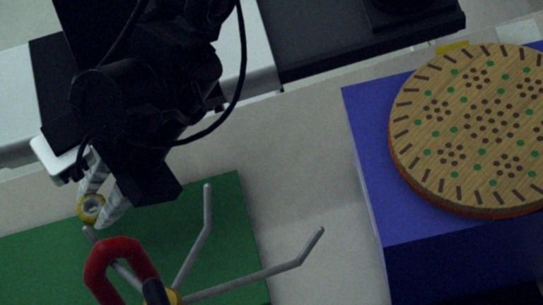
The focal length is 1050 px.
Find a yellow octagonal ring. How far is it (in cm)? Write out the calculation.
Position in the image: (88, 204)
Opposite edges: (82, 220), (95, 193)
Size in the image = √((95 - 82)² + (220 - 193)²) = 30 px
Real size ≈ 2.8 cm
Depth = focal length · real size / size in the image = 1050 · 2.8 / 30 = 98.0 cm
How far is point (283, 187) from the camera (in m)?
1.015
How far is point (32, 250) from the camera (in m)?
1.013
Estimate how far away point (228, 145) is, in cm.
105.4
